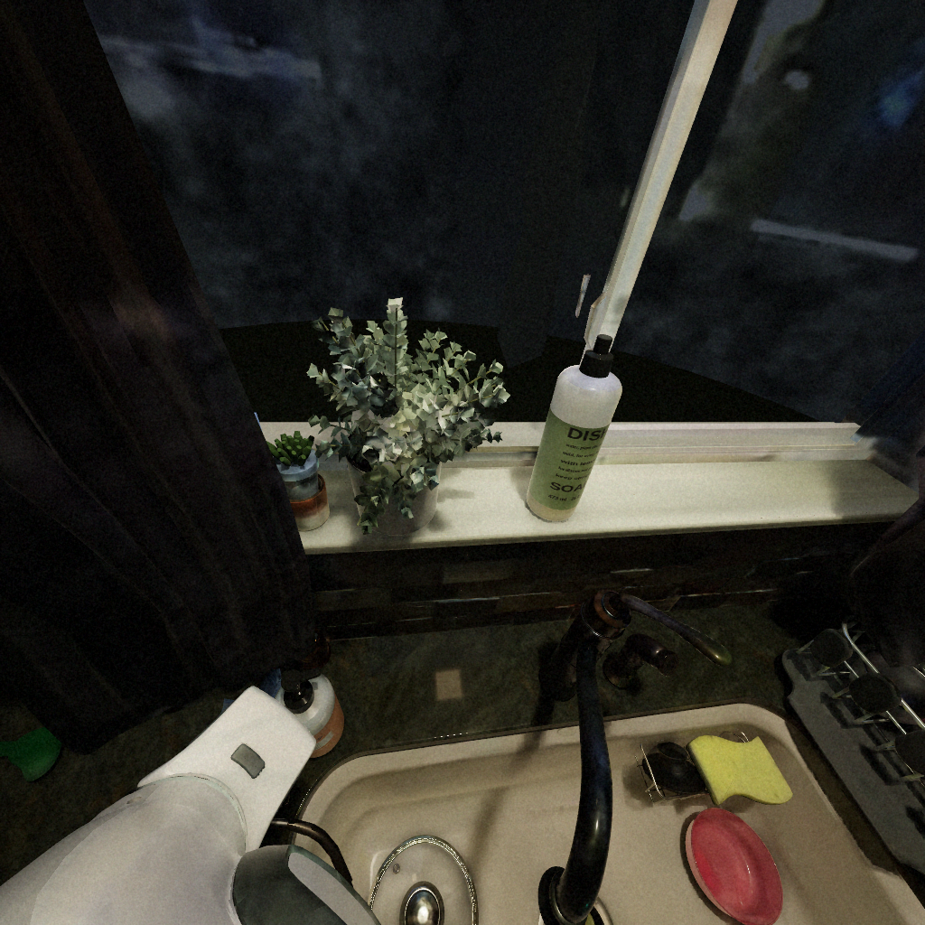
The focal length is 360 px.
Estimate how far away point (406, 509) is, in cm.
30.8
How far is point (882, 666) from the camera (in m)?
0.55
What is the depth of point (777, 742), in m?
0.56
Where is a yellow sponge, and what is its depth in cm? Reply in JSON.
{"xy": [746, 774], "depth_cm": 53.0}
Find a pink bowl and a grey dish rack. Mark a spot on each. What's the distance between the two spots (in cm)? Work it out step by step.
Pink bowl: at (736, 888), depth ≈ 55.5 cm
Grey dish rack: at (840, 717), depth ≈ 53.5 cm
Difference in the image plane ≈ 30.7 cm
Depth difference = 55.5 − 53.5 = 2.0 cm
Straight-line distance = √(difference in the image plane² + depth difference²) = √(30.7² + 2.0²) = 30.8 cm
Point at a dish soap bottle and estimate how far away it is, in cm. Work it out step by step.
Position in the image: (568, 415)
Opposite edges: (542, 435), (598, 451)
Size in the image = √((598 − 542)² + (451 − 435)²) = 58 px
Physical size ≈ 6.0 cm
Distance = focal length × physical size / size in the image = 360 × 6.0 / 58 = 37.2 cm
